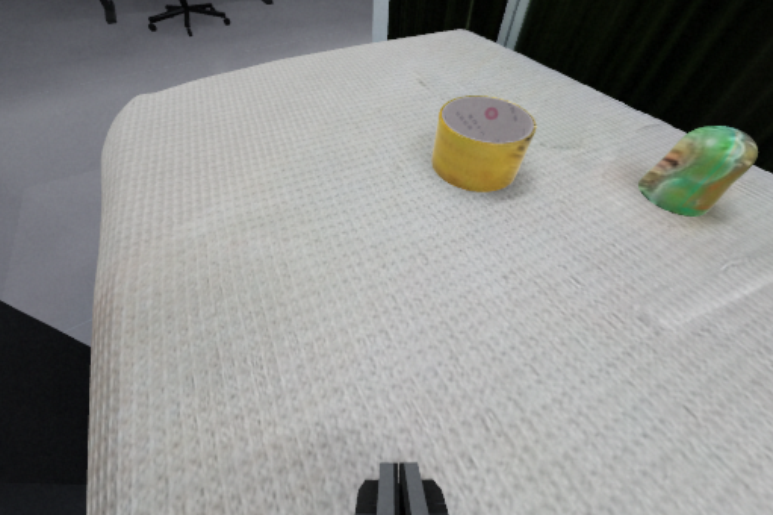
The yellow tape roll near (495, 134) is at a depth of 12.7 in.
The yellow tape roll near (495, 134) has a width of 3.1 in.
